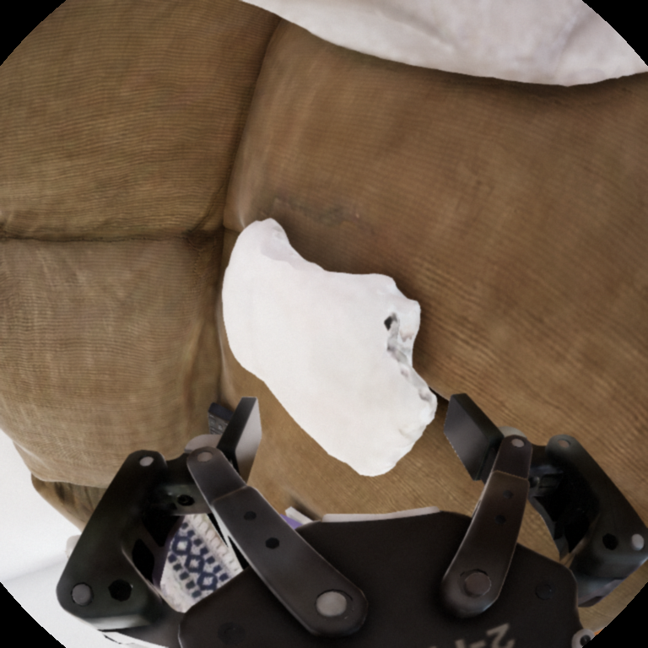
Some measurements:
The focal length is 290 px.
What up/down adjustment of the end effector, in its own frame, centers it on the white cloth at (311, 347)? (in millimeters) Answer: Up: 21 millimeters.
To center point (202, 118) on the gripper's axis, what sideways and vertical motion is required? (in millimeters) Answer: Left: 124 millimeters, then up: 201 millimeters.
where's point (265, 63) from the tool tip, lateral vertical and depth
(in millimeters) Answer: Left: 68 millimeters, then up: 255 millimeters, then forward: 114 millimeters.
In which direction and by how much should the end effector translate sideways to align with the white cloth at (311, 347)? (in millimeters) Answer: Left: 21 millimeters.
would 11 millimeters of forward travel leave the gripper short of the white cloth at (311, 347) Answer: Yes.
In this image, how far are the gripper's fingertips from point (213, 395)? (in millimeters) Answer: 331 millimeters.
